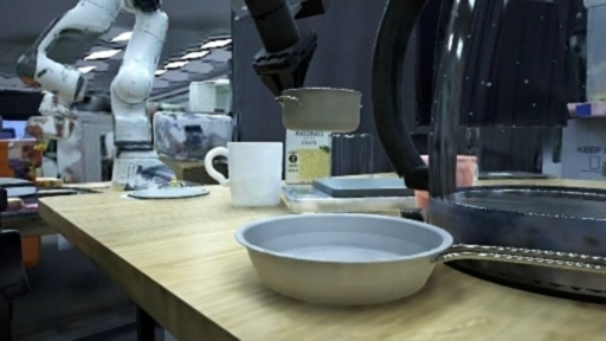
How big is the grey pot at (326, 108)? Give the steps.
Real size ≈ 10.9 cm
Opposite edges: (283, 110), (359, 110)
Apparent size = 359 - 283 = 76 px
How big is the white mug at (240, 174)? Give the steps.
Real size ≈ 9.1 cm
Opposite edges: (209, 174), (281, 174)
Apparent size = 281 - 209 = 72 px
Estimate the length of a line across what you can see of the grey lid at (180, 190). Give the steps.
Real size ≈ 10.0 cm
Opposite edges: (144, 190), (208, 190)
Apparent size = 208 - 144 = 64 px
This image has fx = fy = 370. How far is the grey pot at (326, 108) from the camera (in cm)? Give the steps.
Depth = focal length × real size / apparent size = 370 × 10.9 / 76 = 53.1 cm
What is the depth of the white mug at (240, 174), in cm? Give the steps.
Depth = focal length × real size / apparent size = 370 × 9.1 / 72 = 46.8 cm
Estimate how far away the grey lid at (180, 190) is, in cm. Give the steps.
Depth = focal length × real size / apparent size = 370 × 10.0 / 64 = 57.8 cm
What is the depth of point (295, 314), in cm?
16.5
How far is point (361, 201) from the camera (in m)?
0.432
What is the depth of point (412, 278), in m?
0.175
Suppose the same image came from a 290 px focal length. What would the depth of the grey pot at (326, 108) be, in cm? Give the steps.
Depth = focal length × real size / apparent size = 290 × 10.9 / 76 = 41.6 cm
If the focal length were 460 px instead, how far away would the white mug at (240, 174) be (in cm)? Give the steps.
Depth = focal length × real size / apparent size = 460 × 9.1 / 72 = 58.1 cm
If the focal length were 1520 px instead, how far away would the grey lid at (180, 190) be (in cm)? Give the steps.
Depth = focal length × real size / apparent size = 1520 × 10.0 / 64 = 237.5 cm
